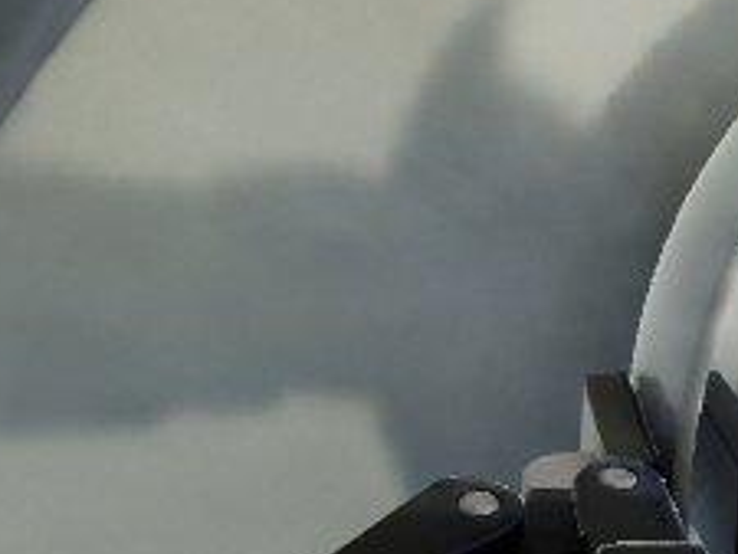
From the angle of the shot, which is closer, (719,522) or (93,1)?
(719,522)

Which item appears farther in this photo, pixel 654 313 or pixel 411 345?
pixel 411 345

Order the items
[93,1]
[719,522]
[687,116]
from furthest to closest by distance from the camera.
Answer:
1. [687,116]
2. [93,1]
3. [719,522]

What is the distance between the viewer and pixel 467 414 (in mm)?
192

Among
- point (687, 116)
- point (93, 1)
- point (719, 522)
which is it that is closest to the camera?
point (719, 522)

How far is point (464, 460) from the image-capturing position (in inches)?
7.67

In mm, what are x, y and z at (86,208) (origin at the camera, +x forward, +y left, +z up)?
(166, 46, 11)

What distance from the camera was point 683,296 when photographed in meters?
0.141

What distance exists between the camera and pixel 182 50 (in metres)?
0.162

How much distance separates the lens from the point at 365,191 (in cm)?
17.5

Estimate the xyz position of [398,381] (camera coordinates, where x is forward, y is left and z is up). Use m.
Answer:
(0.187, -0.006, -0.020)

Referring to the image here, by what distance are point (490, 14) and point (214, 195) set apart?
5.8 centimetres

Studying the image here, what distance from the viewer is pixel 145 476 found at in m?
0.181

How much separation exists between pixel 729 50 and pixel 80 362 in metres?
0.134

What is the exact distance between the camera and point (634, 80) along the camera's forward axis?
0.181m

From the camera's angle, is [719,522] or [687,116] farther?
[687,116]

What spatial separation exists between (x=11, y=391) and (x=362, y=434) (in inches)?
2.45

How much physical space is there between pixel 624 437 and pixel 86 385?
9.3 cm

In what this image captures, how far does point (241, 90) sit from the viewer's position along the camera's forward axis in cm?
16.6

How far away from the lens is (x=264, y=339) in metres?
0.179

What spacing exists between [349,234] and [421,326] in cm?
2.3

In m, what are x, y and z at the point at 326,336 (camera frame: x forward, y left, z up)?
(0.181, 0.008, -0.011)
